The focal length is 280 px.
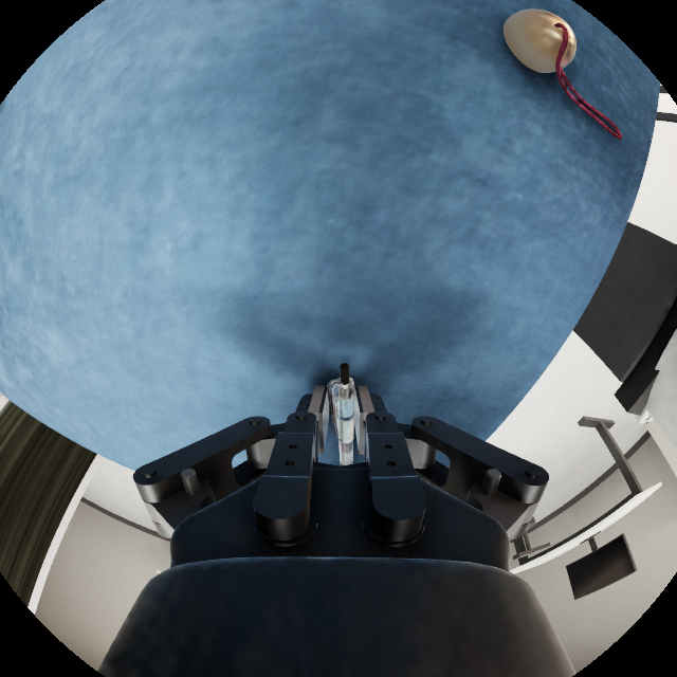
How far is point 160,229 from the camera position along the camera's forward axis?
0.106 metres

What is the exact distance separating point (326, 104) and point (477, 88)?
6.2 cm

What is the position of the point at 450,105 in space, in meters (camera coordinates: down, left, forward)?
(-0.091, -0.044, 0.078)

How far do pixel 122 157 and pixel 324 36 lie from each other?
0.101 metres

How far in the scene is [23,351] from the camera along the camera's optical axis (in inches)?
5.93

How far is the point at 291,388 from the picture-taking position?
0.159m

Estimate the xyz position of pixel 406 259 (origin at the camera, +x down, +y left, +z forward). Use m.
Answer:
(-0.034, -0.029, 0.117)

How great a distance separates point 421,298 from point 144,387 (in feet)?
0.609

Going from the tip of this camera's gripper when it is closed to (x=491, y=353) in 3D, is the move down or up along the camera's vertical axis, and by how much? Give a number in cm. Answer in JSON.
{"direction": "up", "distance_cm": 2.8}

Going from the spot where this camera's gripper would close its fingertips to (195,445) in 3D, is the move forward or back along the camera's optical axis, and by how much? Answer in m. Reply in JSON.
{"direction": "back", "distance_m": 0.065}

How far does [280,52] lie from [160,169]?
70mm

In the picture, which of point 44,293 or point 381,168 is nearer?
point 381,168

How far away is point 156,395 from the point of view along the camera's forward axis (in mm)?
167

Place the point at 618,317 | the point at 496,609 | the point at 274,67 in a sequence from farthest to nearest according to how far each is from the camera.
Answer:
the point at 618,317 → the point at 274,67 → the point at 496,609

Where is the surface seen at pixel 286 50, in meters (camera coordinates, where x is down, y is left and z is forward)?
(-0.109, 0.020, 0.066)

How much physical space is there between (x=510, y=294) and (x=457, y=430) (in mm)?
75

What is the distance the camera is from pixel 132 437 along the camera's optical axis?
202mm

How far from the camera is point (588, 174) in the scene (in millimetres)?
84

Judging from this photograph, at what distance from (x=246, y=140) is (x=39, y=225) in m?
0.150

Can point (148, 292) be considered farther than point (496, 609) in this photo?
Yes

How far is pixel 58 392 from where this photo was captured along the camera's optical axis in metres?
0.178

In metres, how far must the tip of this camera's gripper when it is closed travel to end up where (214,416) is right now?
0.092

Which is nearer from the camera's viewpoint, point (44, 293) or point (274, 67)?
point (274, 67)

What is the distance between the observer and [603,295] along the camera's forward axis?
0.654ft

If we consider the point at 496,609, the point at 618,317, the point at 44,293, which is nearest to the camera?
the point at 496,609

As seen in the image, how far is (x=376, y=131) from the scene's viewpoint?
8.7 cm

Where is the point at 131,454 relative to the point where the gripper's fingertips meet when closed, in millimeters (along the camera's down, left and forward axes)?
(83, 216, 72)
